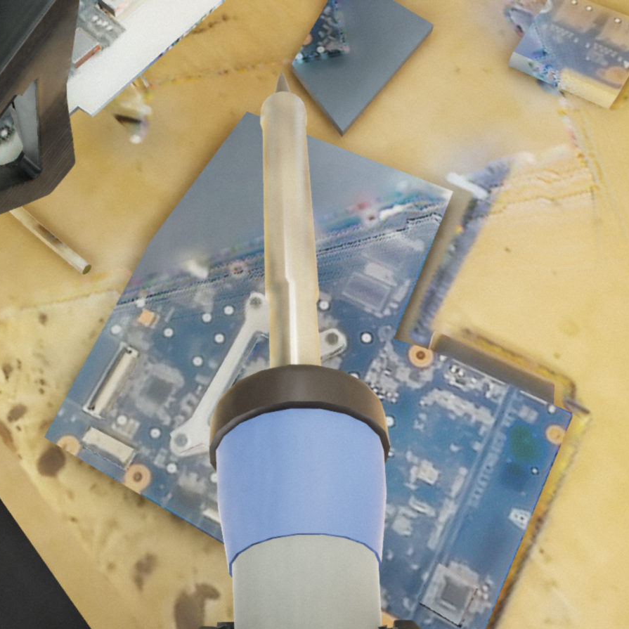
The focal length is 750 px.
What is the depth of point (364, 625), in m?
0.087
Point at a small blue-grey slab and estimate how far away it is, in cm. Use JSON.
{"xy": [355, 38], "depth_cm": 28.8}
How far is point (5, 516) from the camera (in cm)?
58.7
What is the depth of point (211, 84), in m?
0.287
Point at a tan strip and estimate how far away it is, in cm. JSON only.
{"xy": [58, 248], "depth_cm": 26.4}
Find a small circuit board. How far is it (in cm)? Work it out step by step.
Location: (578, 51)
Opposite edges: (562, 89), (599, 5)
Size in pixels = sqrt((599 - 562)^2 + (89 - 5)^2) = 92 px
Actual size ≈ 3.6 cm
Distance = focal length * actual size / size in pixels = 750 * 3.6 / 92 = 29.3 cm
